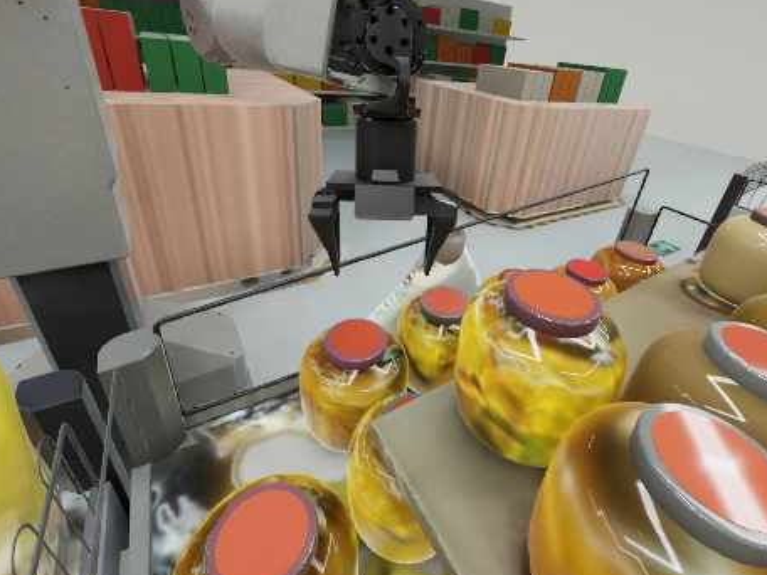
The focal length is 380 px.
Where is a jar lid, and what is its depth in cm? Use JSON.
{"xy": [367, 352], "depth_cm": 42.1}
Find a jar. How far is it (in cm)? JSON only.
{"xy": [559, 384], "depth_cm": 25.3}
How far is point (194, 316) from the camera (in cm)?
102.8
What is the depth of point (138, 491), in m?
0.39
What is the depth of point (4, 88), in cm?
43.8
